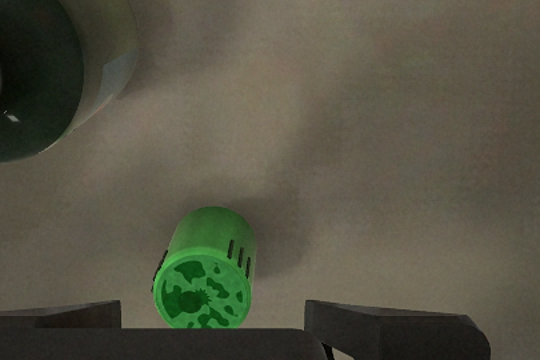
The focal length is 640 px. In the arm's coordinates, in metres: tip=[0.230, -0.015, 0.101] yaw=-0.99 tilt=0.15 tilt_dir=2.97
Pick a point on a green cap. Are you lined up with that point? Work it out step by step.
Green cap: pixel (208, 239)
Where the gripper would land: (224, 263)
Error right in the picture ~ -0.007 m
Error up in the picture ~ 0.004 m
Picture right, in the arm's axes = (cos(yaw), sin(yaw)) = (cos(-0.99), sin(-0.99)) = (0.549, -0.836)
Picture up, in the arm's axes = (-sin(yaw), cos(yaw)) = (0.836, 0.549)
Move = error right * picture right + error up * picture up = -0.007 * (0.549, -0.836) + 0.004 * (0.836, 0.549) = (0.000, 0.008) m
Goal = tip + move = (0.230, -0.015) + (0.000, 0.008) = (0.230, -0.007) m
Distance to move = sqrt(0.000**2 + 0.008**2) = 0.008 m
Lined up (within 0.02 m)? 0.008 < 0.02, so yes
